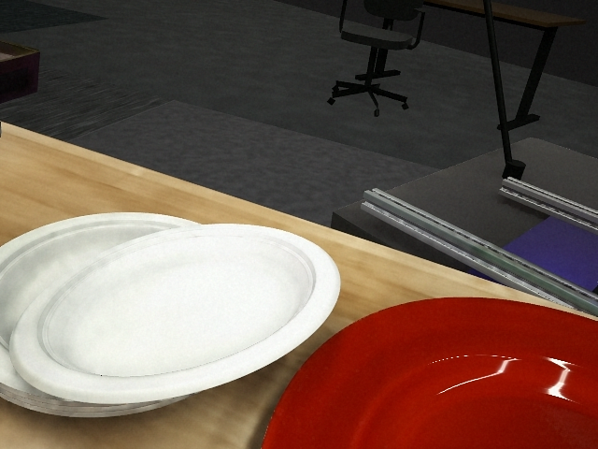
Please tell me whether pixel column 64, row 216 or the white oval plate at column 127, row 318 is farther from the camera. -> pixel column 64, row 216
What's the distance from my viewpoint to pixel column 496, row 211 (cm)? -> 79.0
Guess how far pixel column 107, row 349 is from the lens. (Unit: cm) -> 23.5
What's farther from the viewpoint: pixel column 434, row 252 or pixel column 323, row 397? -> pixel column 434, row 252
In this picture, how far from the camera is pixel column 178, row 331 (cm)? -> 24.2
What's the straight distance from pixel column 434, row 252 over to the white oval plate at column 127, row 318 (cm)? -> 48.5
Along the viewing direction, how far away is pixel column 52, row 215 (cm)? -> 36.7
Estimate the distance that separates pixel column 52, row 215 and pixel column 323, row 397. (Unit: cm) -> 24.8
